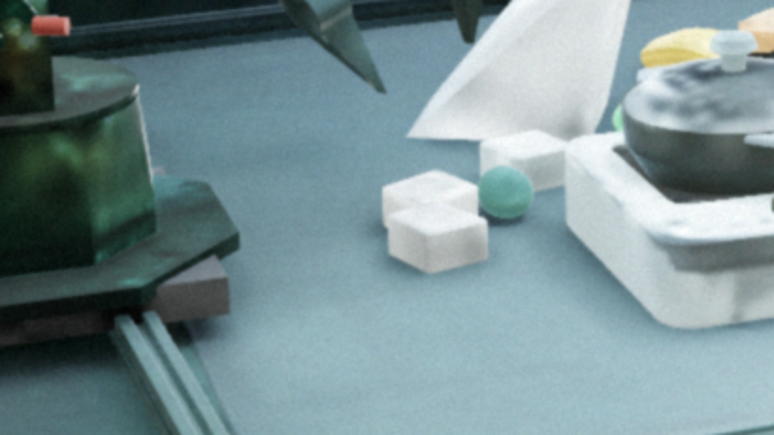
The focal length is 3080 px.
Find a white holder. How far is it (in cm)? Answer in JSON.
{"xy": [552, 59], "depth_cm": 177.9}
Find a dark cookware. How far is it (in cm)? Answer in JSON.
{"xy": [675, 95], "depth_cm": 157.1}
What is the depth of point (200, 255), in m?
1.52
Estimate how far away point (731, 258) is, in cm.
149.9
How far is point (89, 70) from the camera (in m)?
1.57
